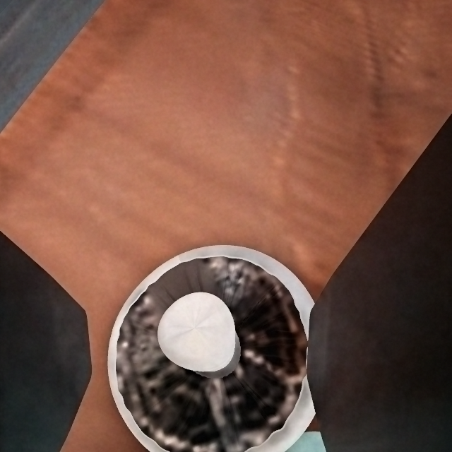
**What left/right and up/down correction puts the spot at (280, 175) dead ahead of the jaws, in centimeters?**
Right by 1.9 centimetres, then up by 1.1 centimetres

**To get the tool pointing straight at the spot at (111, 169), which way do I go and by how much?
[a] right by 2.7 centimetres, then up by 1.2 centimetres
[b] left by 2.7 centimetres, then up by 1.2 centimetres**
[b]

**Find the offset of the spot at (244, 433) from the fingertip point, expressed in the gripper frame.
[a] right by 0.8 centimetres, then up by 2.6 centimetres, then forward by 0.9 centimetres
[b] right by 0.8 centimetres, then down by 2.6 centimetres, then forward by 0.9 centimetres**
[b]

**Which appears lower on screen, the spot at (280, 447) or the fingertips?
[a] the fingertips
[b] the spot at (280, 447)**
[b]

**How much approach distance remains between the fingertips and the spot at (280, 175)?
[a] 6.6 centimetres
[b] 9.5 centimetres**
[a]

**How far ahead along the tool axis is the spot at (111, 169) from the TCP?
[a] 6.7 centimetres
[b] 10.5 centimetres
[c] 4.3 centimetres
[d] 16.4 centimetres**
[a]

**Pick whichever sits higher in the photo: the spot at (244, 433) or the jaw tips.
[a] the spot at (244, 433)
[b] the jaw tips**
[b]

